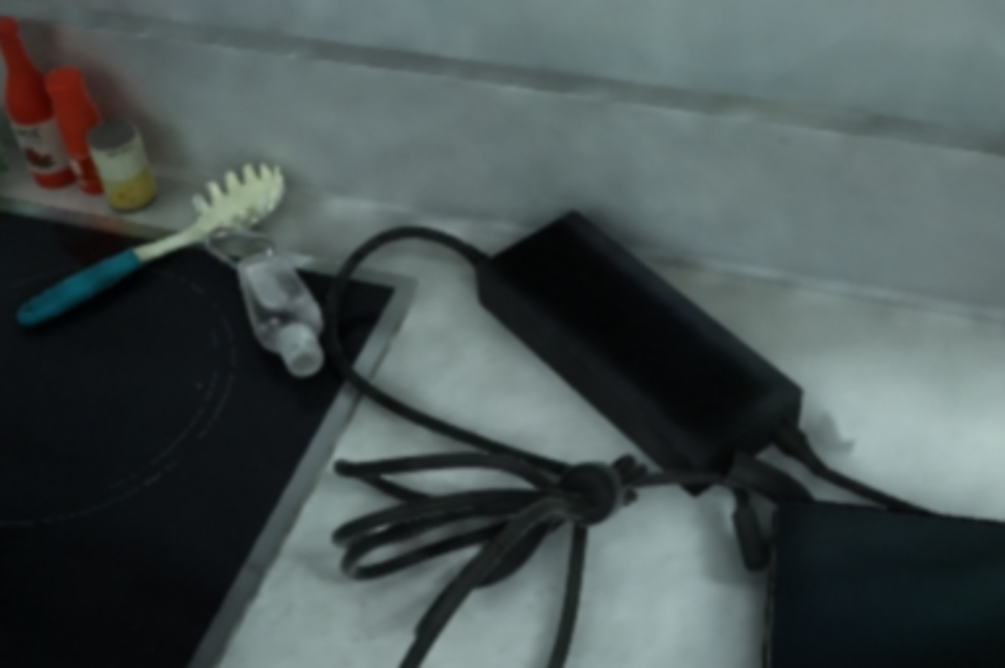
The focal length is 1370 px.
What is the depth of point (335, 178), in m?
0.783
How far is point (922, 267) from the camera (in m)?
0.682
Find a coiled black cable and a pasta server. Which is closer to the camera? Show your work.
Coiled black cable: at (586, 504), depth: about 55.2 cm
Pasta server: at (66, 293), depth: about 73.5 cm
Comparison: 55.2 < 73.5
Answer: coiled black cable
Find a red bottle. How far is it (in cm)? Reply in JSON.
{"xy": [63, 92], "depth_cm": 76.6}
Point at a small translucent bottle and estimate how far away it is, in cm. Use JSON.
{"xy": [275, 322], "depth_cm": 68.8}
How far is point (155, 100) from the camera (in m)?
0.790
